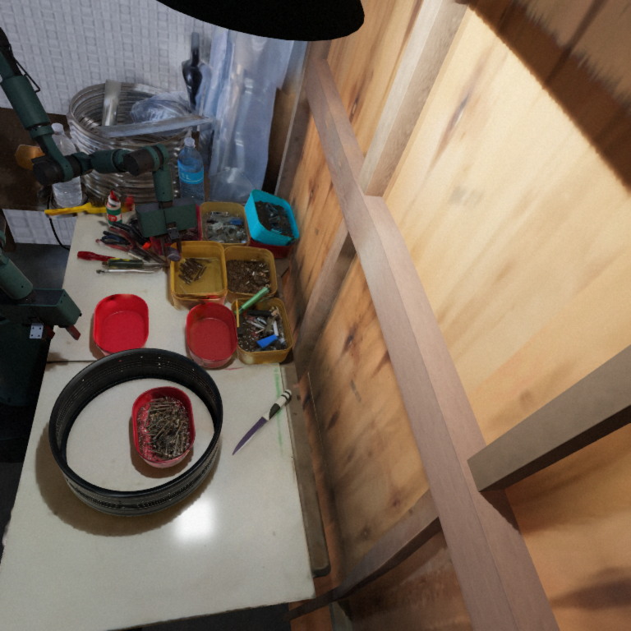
**Question:** Tell me if the red bin near <140, 399> would slide into a 0.3 m opening without touching the sides.
(a) Yes
(b) No
**Answer:** (a)

**Question:** How long is the red bin near <140, 399>, measured along its longest visible side?
(a) 0.20 m
(b) 0.12 m
(c) 0.08 m
**Answer:** (a)

**Question:** Compare the depth of the metal strip near <135, 130> and the black drum shell near <182, 486>; which is closer to the camera?
(a) the metal strip
(b) the black drum shell
**Answer:** (b)

**Question:** Quick check: how far is the metal strip near <135, 130> from the yellow bin near <269, 257>?
(a) 0.87 m
(b) 0.39 m
(c) 0.58 m
(d) 0.26 m
**Answer:** (c)

**Question:** Could you figure out which of the yellow bin near <269, 257> and the red bin near <140, 399> is farther away?
(a) the red bin
(b) the yellow bin
**Answer:** (b)

